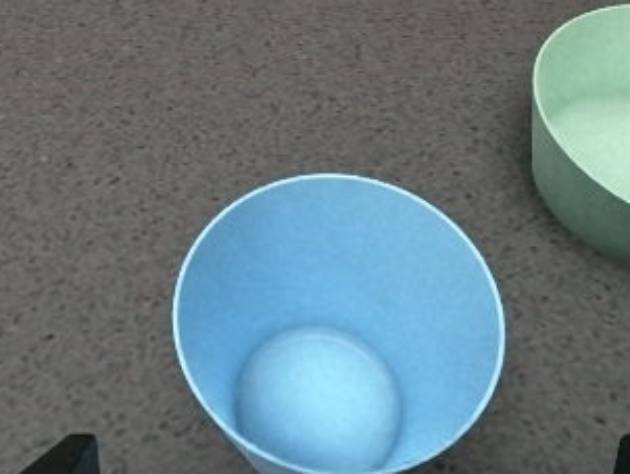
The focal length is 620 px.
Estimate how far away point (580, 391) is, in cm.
20.9
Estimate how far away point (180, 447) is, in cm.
19.9
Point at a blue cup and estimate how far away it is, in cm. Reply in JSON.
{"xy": [309, 280], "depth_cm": 19.7}
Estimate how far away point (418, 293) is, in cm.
17.7
